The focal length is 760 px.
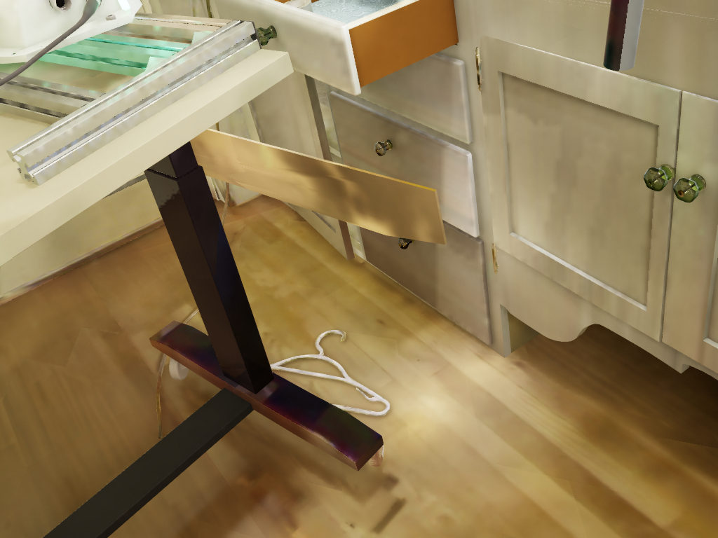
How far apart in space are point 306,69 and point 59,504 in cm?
99.0

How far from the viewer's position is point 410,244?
1.69m

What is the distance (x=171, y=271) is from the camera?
6.916 feet

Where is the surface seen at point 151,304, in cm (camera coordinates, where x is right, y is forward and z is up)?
(-54.8, 200.1, -9.4)

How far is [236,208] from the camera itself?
2318 mm

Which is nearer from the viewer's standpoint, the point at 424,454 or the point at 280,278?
the point at 424,454

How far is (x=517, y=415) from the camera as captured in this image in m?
1.48

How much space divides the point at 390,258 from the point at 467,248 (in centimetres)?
34.5

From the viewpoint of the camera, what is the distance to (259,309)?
1.90 meters

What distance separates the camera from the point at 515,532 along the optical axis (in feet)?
4.18

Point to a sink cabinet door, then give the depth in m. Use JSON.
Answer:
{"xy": [558, 192], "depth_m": 1.207}

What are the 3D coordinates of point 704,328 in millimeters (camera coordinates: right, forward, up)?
(487, 1067, -84)

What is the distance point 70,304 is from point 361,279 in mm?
816

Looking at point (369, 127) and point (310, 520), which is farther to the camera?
point (369, 127)

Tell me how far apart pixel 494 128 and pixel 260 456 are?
0.79m

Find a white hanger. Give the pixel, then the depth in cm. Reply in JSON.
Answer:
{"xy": [350, 380], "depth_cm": 162.8}

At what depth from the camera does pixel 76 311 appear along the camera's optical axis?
6.695 ft

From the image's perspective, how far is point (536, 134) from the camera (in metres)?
1.19

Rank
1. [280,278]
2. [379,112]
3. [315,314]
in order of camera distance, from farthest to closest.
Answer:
[280,278] → [315,314] → [379,112]
